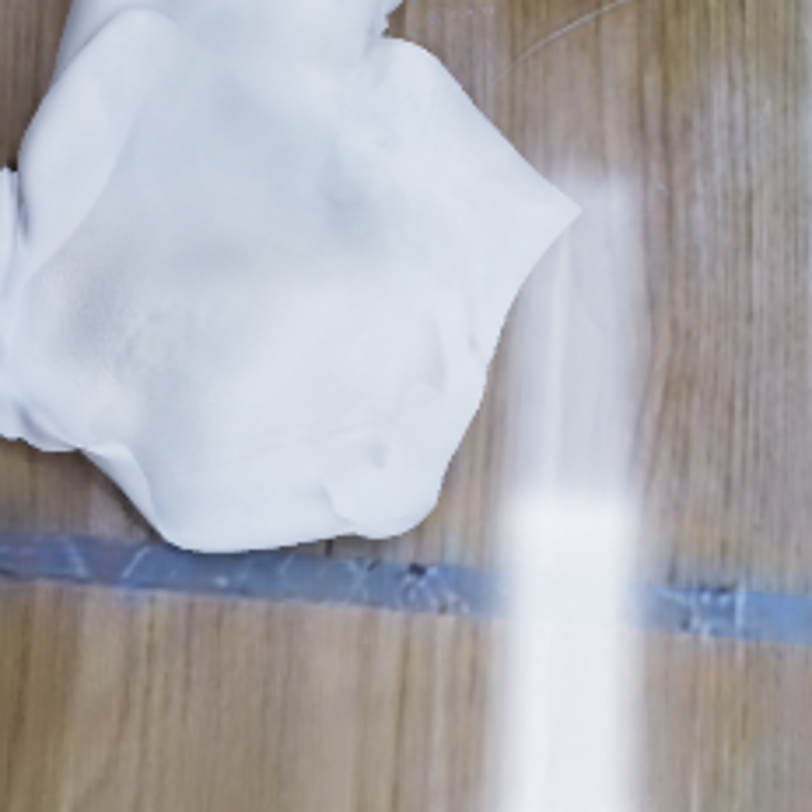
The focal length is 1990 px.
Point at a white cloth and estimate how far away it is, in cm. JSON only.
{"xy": [302, 320], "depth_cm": 75.4}
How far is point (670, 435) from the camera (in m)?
0.788
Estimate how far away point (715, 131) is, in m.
0.809
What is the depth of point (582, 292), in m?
0.789
